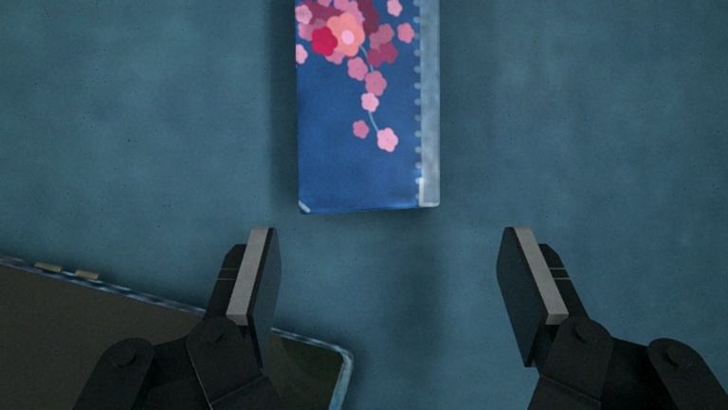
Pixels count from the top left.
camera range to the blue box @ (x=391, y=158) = 16.4 cm
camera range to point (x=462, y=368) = 20.7 cm
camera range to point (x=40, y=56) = 18.8 cm
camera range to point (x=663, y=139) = 20.9 cm
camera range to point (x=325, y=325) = 20.1 cm
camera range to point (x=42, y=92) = 18.9 cm
